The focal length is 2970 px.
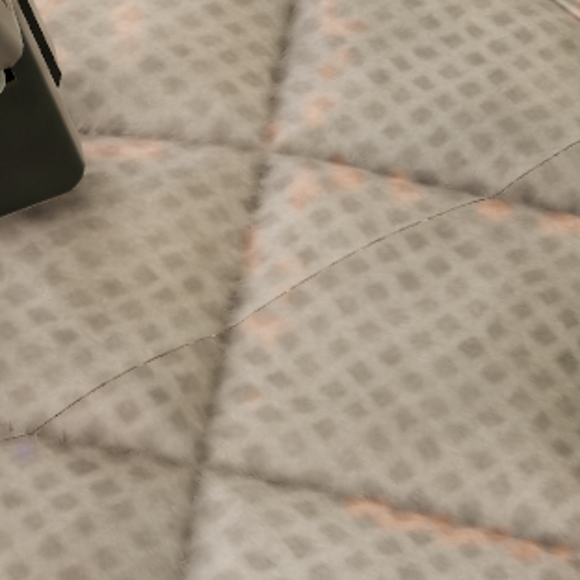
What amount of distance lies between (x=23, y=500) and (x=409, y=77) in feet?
0.287

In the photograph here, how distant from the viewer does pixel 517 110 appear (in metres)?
0.382

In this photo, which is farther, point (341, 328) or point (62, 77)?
point (62, 77)

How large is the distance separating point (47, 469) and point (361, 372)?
4.0 cm

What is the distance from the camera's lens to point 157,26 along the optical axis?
0.386 metres

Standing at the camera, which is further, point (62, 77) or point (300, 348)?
point (62, 77)

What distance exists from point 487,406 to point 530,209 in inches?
1.40

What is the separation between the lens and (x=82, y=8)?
38.9 centimetres

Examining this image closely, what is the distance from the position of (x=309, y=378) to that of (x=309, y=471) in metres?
0.012

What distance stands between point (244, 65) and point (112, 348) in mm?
54

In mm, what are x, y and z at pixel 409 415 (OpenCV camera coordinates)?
(14, 15, 346)

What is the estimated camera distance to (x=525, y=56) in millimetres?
390

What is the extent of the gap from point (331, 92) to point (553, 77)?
3.0 centimetres

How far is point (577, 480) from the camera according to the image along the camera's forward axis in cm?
34.4

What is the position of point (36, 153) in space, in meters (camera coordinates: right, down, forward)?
(-0.030, -0.016, 0.351)

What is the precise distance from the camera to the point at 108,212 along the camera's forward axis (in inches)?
14.25

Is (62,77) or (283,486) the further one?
(62,77)

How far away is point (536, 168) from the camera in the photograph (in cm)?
37.7

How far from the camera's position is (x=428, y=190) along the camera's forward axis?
0.373 meters

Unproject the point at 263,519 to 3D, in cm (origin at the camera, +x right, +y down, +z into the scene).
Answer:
(-0.3, 2.6, 33.4)

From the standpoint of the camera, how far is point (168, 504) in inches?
13.18
